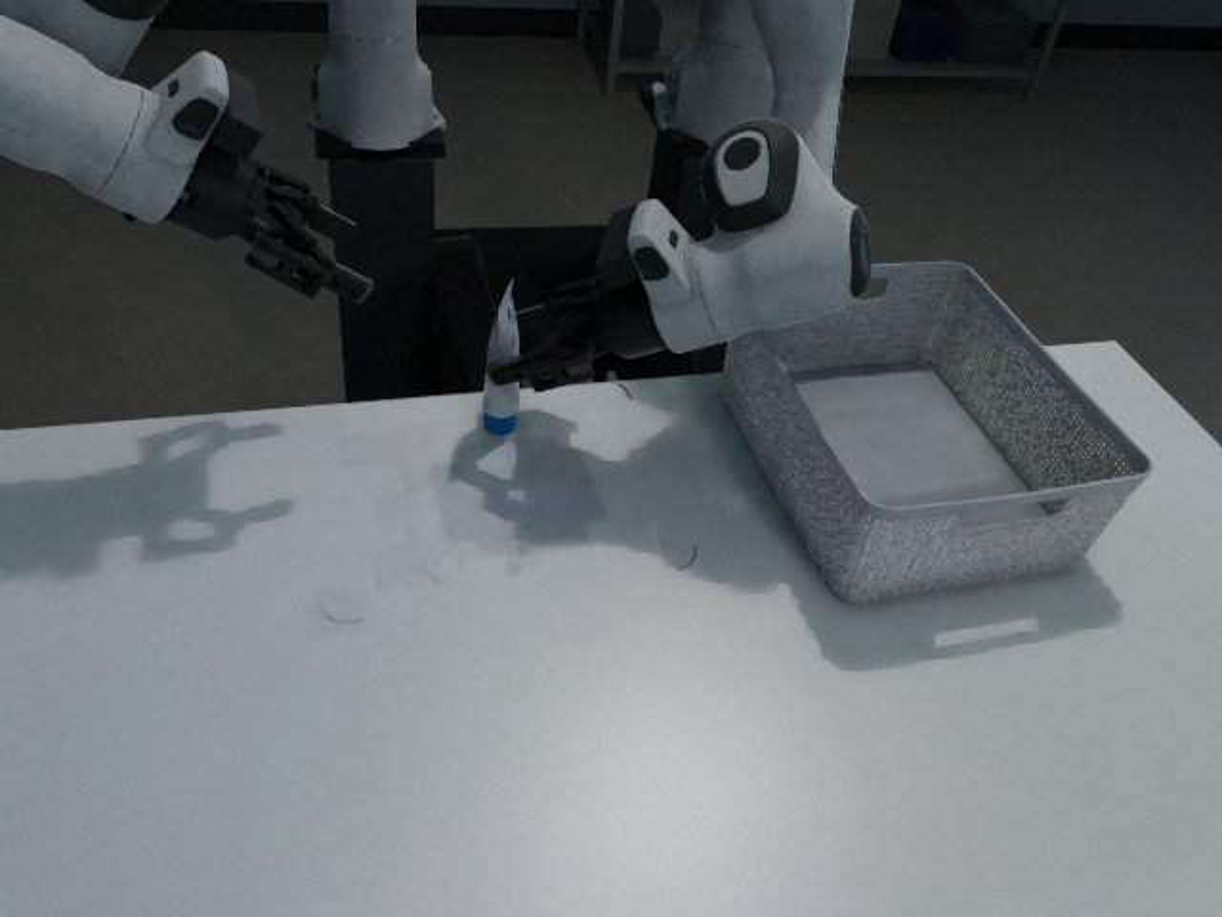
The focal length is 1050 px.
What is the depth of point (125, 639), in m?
0.805
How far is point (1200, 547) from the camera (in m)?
1.017
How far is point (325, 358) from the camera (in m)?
2.304
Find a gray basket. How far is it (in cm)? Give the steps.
Location: (913, 459)
Edges: (788, 515), (1063, 366)
Apparent size = √((1063 − 788)² + (515 − 366)²) = 313 px
Physical size ≈ 30.5 cm
Distance = focal length × physical size ÷ apparent size = 1050 × 30.5 ÷ 313 = 102.3 cm
